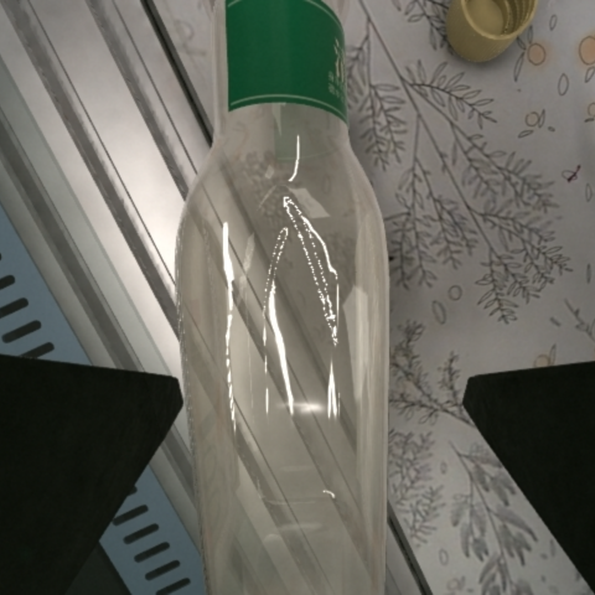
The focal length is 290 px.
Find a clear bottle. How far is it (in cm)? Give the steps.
Pixel: (295, 169)
Opposite edges: (176, 297), (390, 297)
Span in pixels = 390 - 176 = 214 px
Real span ≈ 5.1 cm
Distance = focal length × real span / span in pixels = 290 × 5.1 / 214 = 6.9 cm
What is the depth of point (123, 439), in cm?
6.8
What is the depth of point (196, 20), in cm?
11.6
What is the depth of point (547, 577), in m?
0.15
